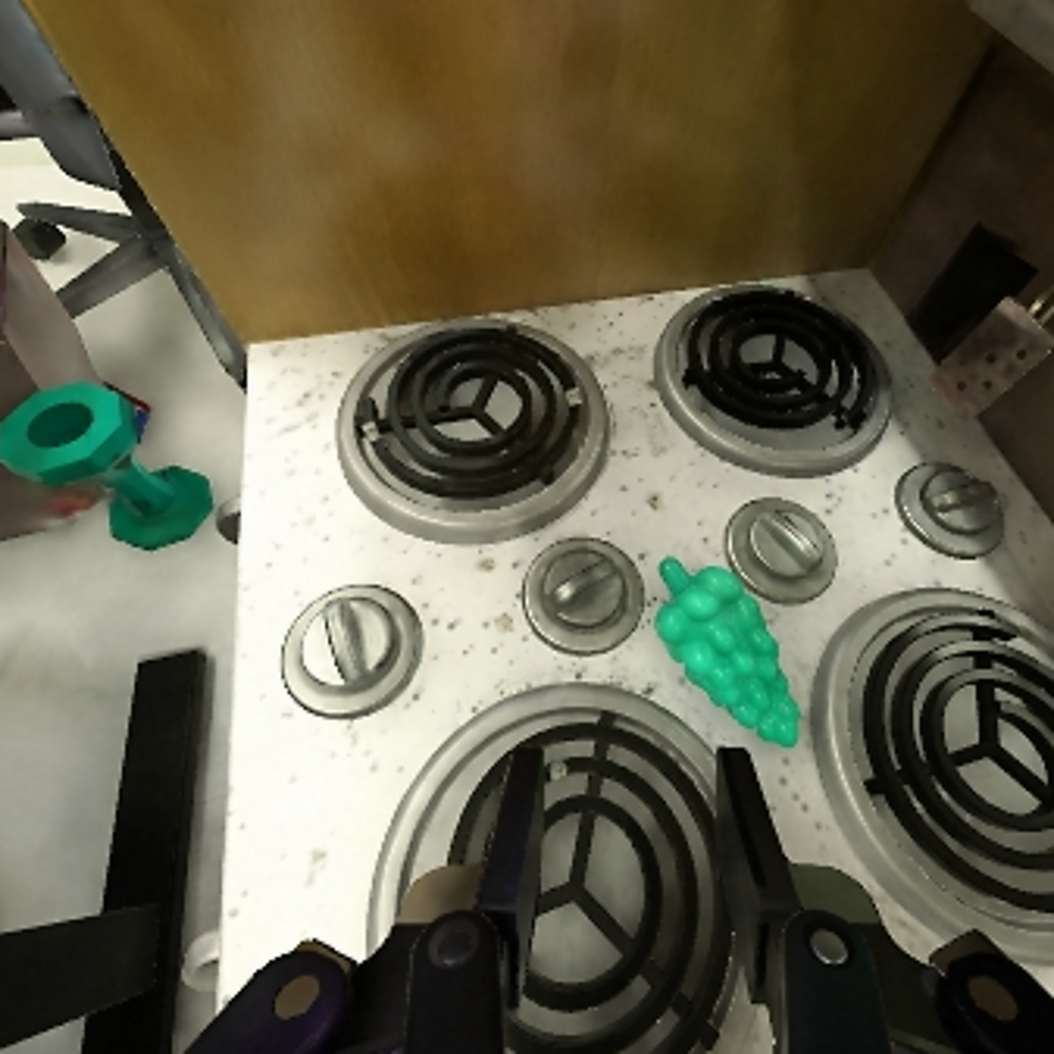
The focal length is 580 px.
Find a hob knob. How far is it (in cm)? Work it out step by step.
Pixel: (342, 648)
Edge pixels: (301, 642), (396, 642)
Apparent size = 396 - 301 = 95 px
Real size ≈ 3.5 cm
Depth = focal length · real size / apparent size = 580 · 3.5 / 95 = 21.4 cm
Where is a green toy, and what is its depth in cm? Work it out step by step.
Pixel: (695, 636)
Edge pixels: (661, 560), (797, 740)
Apparent size = √((797 - 661)² + (740 - 560)²) = 226 px
Real size ≈ 8.3 cm
Depth = focal length · real size / apparent size = 580 · 8.3 / 226 = 21.3 cm
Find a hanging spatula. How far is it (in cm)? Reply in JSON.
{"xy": [1014, 336], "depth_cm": 23.0}
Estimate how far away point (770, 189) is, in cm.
31.6
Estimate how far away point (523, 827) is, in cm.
10.1
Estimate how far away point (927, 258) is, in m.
0.341
